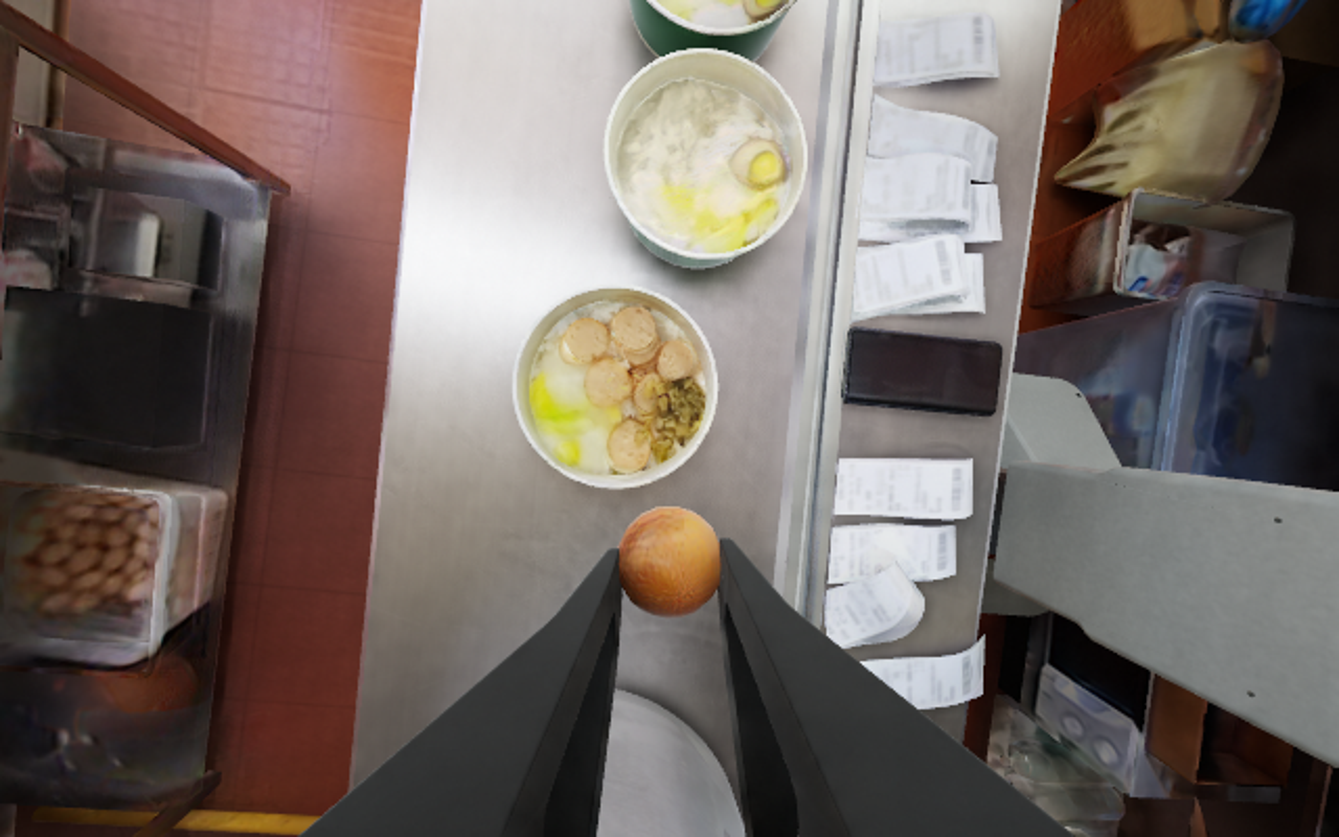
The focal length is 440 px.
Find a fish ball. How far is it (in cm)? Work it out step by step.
Location: (676, 559)
Endpoints: (668, 506), (668, 618)
Size in pixels = 618 - 506 = 112 px
Actual size: about 2.5 cm
Depth = focal length * actual size / size in pixels = 440 * 2.5 / 112 = 9.8 cm
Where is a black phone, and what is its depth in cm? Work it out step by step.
Location: (946, 379)
Endpoints: (917, 409), (925, 334)
Size in pixels = sqrt((925 - 917)^2 + (409 - 334)^2) = 75 px
Actual size: about 7.3 cm
Depth = focal length * actual size / size in pixels = 440 * 7.3 / 75 = 42.8 cm
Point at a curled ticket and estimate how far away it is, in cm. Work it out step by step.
Location: (873, 555)
Endpoints: (830, 554), (955, 550)
Size in pixels = sqrt((955 - 830)^2 + (554 - 550)^2) = 125 px
Actual size: about 13.0 cm
Depth = focal length * actual size / size in pixels = 440 * 13.0 / 125 = 45.8 cm
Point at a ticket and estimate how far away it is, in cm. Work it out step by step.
Location: (902, 285)
Endpoints: (853, 282), (964, 264)
Size in pixels = sqrt((964 - 853)^2 + (282 - 264)^2) = 112 px
Actual size: about 10.6 cm
Depth = focal length * actual size / size in pixels = 440 * 10.6 / 112 = 41.6 cm
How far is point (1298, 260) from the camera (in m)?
1.065
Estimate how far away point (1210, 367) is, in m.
0.835
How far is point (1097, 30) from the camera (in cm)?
110.9
